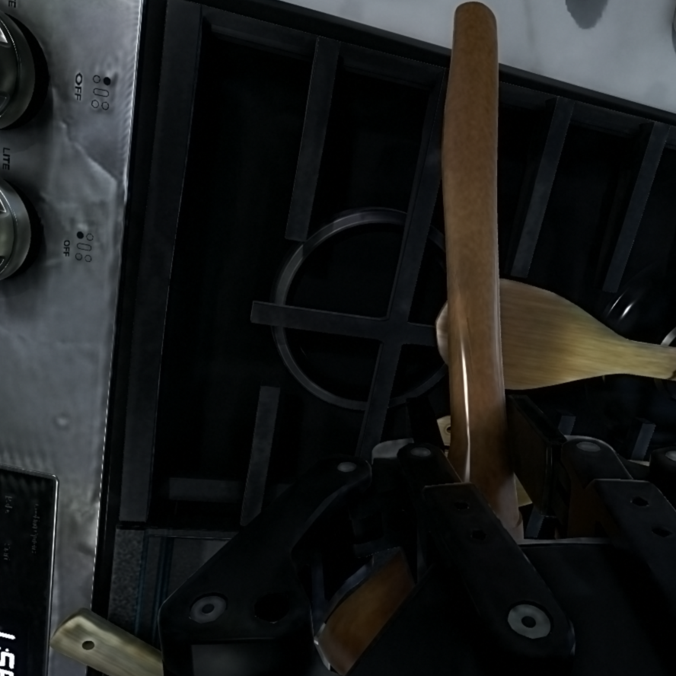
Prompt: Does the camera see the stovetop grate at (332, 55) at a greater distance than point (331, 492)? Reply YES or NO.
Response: YES

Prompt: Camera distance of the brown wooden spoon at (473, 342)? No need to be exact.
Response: 16 cm

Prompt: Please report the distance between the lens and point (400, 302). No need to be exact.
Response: 26 cm

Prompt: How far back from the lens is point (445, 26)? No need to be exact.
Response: 26 cm

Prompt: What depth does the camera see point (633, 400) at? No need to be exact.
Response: 36 cm

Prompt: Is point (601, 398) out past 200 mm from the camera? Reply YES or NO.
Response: YES

